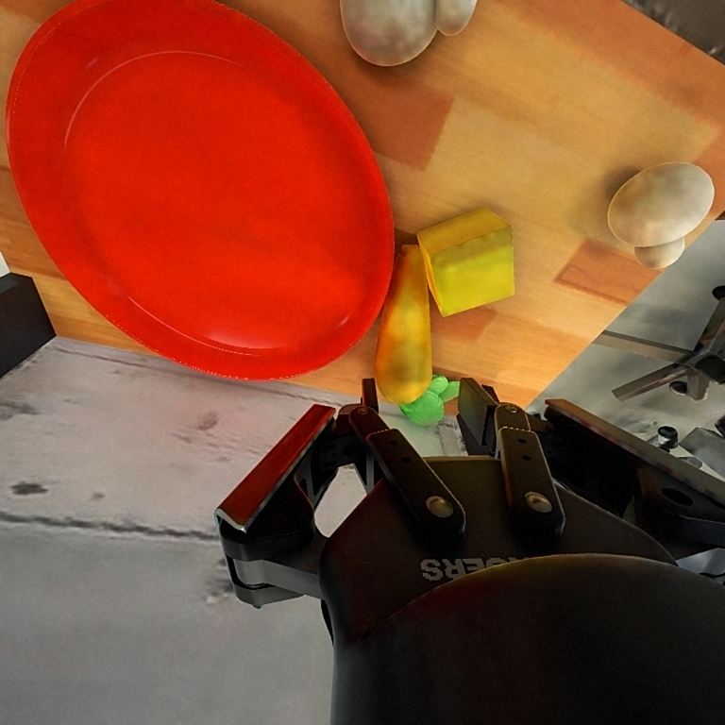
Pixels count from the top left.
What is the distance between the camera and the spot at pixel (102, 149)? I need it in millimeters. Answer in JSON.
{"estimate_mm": 139}
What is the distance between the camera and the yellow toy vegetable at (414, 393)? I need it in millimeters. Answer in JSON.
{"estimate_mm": 201}
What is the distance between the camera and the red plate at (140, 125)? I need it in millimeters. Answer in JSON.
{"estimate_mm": 133}
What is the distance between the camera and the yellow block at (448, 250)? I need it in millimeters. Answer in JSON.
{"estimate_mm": 139}
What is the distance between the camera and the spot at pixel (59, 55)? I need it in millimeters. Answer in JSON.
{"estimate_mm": 110}
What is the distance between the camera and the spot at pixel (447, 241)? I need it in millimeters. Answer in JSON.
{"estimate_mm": 144}
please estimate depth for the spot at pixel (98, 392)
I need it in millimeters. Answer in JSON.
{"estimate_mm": 188}
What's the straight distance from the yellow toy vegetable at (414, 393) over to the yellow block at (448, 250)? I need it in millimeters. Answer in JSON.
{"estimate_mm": 98}
